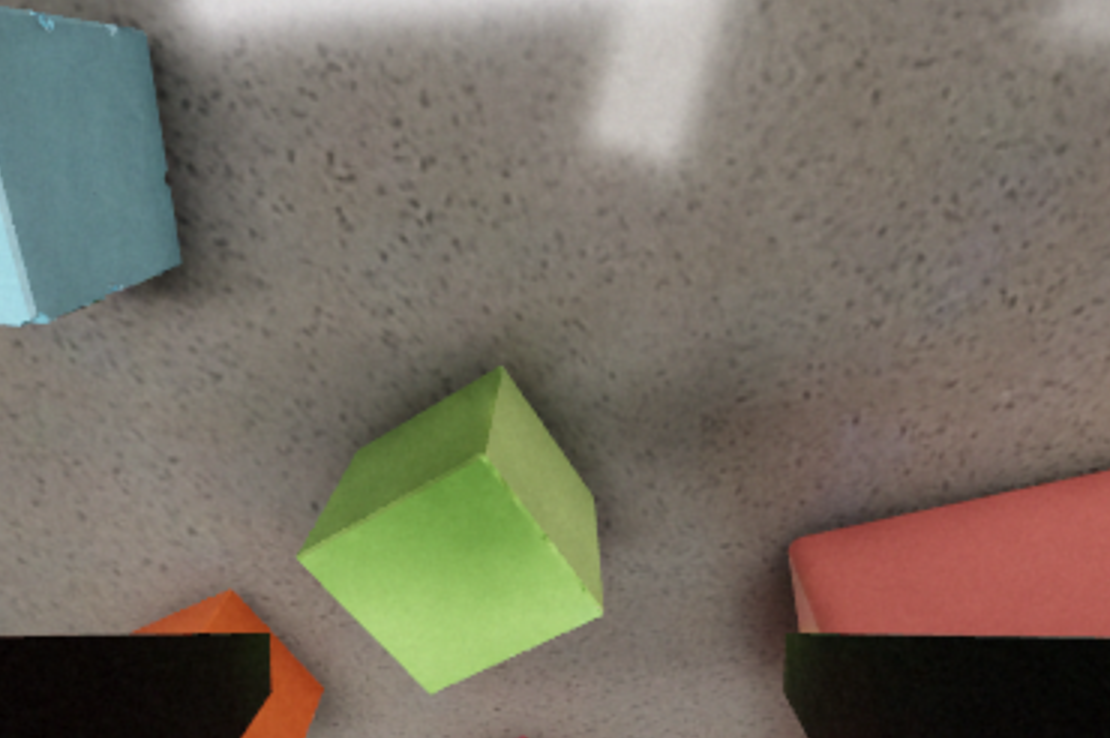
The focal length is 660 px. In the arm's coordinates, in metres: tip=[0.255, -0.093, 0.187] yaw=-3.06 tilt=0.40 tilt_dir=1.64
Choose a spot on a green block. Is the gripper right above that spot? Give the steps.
Green block: at (421, 571)
Where the gripper would land: (542, 393)
Gap right in the picture ≈ -0.028 m
Gap up in the picture ≈ -0.023 m
Picture right, in the arm's axes = (cos(yaw), sin(yaw)) = (cos(-3.06), sin(-3.06)) = (-0.997, -0.082)
Picture up, in the arm's axes = (-sin(yaw), cos(yaw)) = (0.082, -0.997)
Move = gap right · picture right + gap up · picture up = -0.028 · (-0.997, -0.082) + (-0.023) · (0.082, -0.997) = (0.026, 0.025) m
Goal = tip + move = (0.255, -0.093) + (0.026, 0.025) = (0.281, -0.068) m
Length of the move = √(0.026² + 0.025²) = 0.036 m
Lined up (within 0.02 m)? 0.036 ≥ 0.02, so no
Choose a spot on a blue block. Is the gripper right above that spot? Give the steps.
Blue block: at (4, 163)
Where the gripper would land: (542, 393)
Gap right in the picture ≈ -0.096 m
Gap up in the picture ≈ 0.069 m
Picture right, in the arm's axes = (cos(yaw), sin(yaw)) = (cos(-3.06), sin(-3.06)) = (-0.997, -0.082)
Picture up, in the arm's axes = (-sin(yaw), cos(yaw)) = (0.082, -0.997)
Move = gap right · picture right + gap up · picture up = -0.096 · (-0.997, -0.082) + 0.069 · (0.082, -0.997) = (0.101, -0.061) m
Goal = tip + move = (0.255, -0.093) + (0.101, -0.061) = (0.356, -0.154) m
Length of the move = √(0.101² + (-0.061)²) = 0.118 m
Lined up (within 0.02 m)? 0.118 ≥ 0.02, so no
